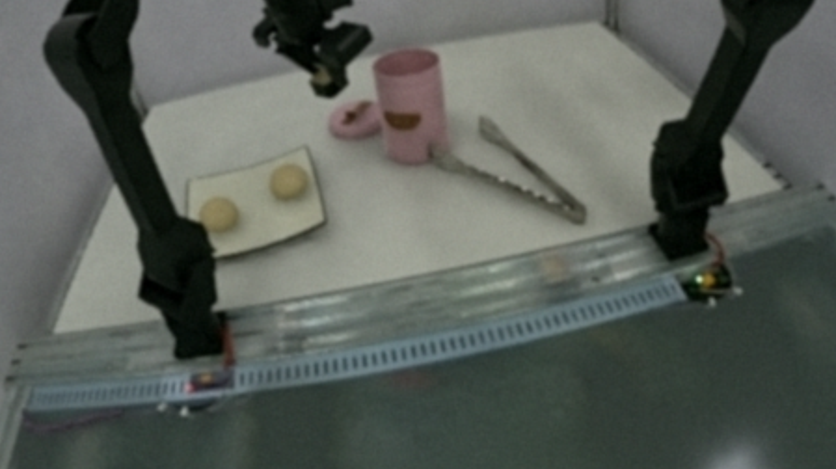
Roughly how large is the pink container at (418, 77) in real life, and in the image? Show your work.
Real size ≈ 18.8 cm
Edges: (403, 48), (420, 165)
Apparent size = sqrt((420 - 403)^2 + (165 - 48)^2) = 118 px
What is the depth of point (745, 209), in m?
0.67
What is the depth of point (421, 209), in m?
0.78
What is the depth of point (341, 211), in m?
0.80
